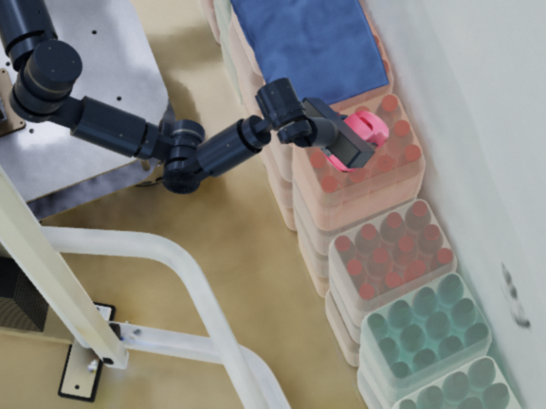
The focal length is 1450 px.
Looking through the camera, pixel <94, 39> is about 12 feet away.
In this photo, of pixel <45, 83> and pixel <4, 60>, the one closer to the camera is pixel <45, 83>.
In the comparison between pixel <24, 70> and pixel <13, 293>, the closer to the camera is pixel <24, 70>.
